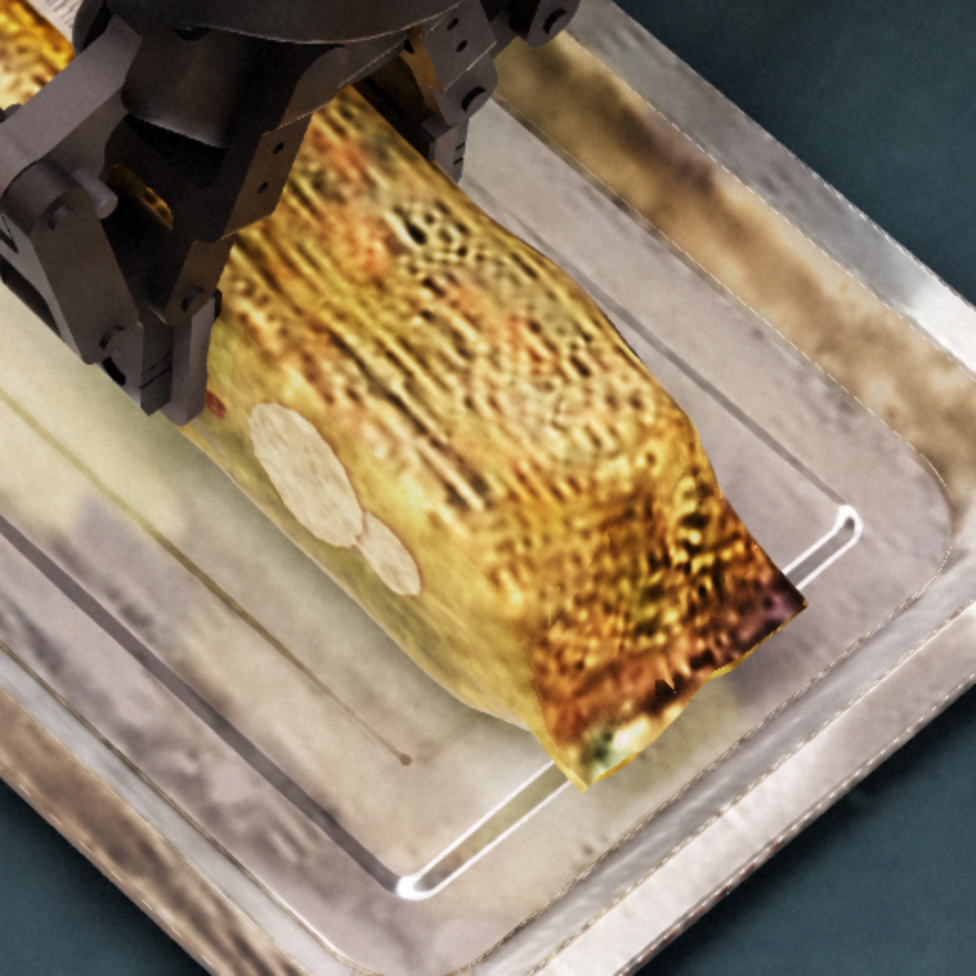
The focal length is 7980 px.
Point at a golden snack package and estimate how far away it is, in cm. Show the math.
Position in the image: (473, 405)
Edge pixels: (338, 584), (605, 313)
Size in pixels = sqrt((605 - 338)^2 + (584 - 313)^2) = 380 px
Real size: about 6.4 cm
Distance from the camera = focal length * real size / size in pixels = 7980 * 6.4 / 380 = 134.4 cm
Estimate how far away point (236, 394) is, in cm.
132.1
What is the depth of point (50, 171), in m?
1.243
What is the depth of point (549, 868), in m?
1.315
